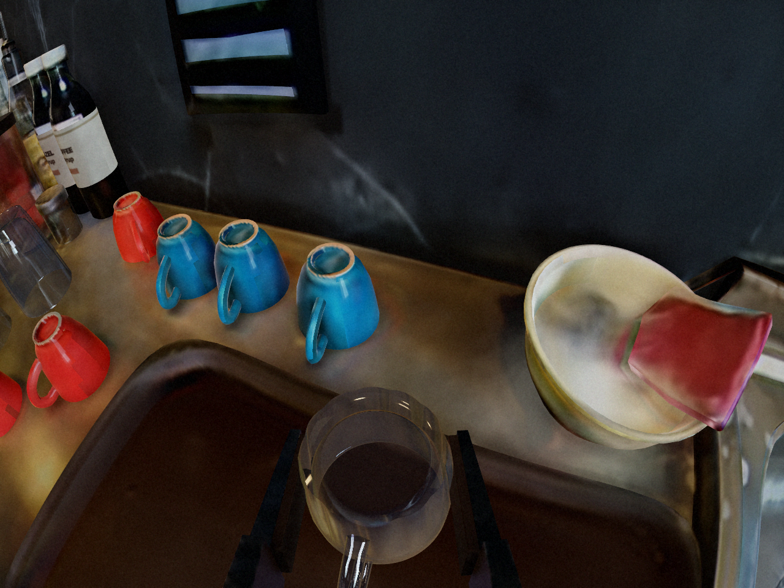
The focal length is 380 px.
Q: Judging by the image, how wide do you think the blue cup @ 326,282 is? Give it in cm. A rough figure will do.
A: Around 6 centimetres.
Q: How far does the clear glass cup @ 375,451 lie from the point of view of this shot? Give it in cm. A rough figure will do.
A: Around 9 centimetres.
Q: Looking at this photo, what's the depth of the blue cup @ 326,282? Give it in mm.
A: Around 245 millimetres.
